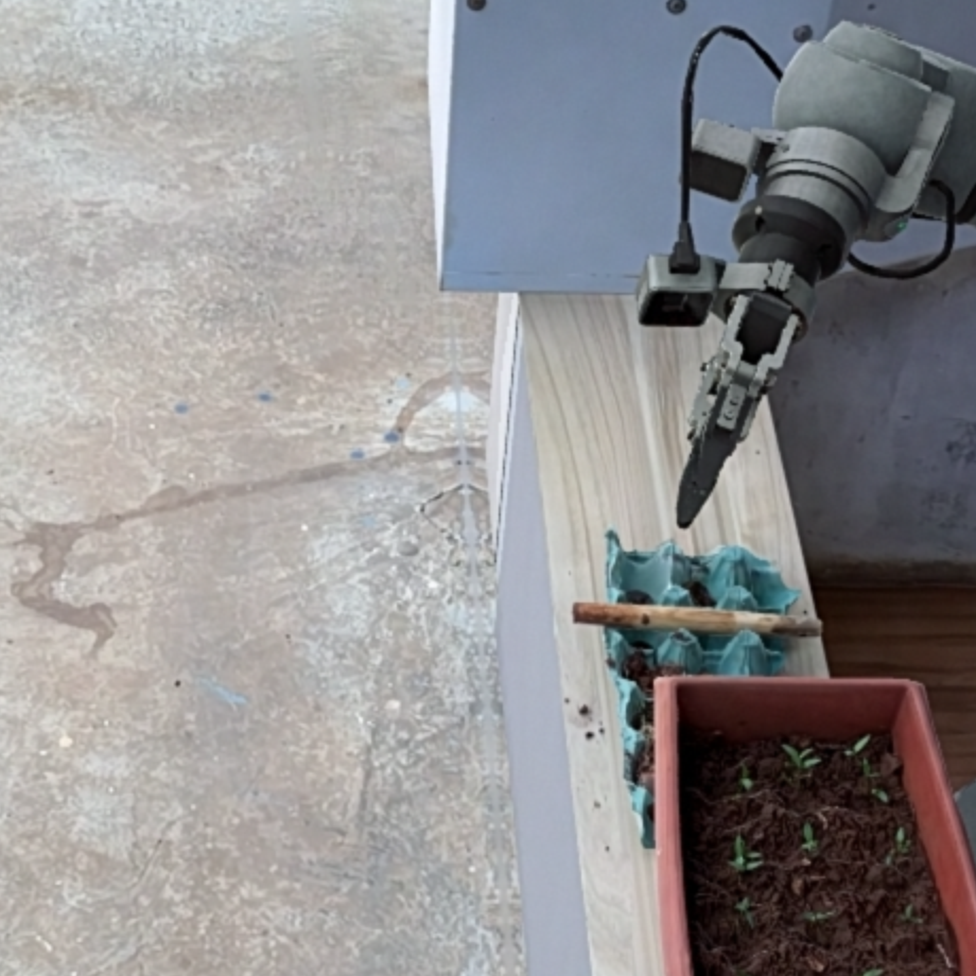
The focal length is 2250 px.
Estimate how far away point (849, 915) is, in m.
1.445
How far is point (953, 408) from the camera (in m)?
2.389
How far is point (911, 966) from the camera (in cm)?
142.0
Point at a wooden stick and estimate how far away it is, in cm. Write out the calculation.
Location: (652, 620)
Opposite edges: (570, 611), (820, 630)
Span in pixels = sqrt((820 - 570)^2 + (630 - 611)^2) = 251 px
True span: about 19.4 cm
Distance = focal length * true span / span in pixels = 2250 * 19.4 / 251 = 173.9 cm
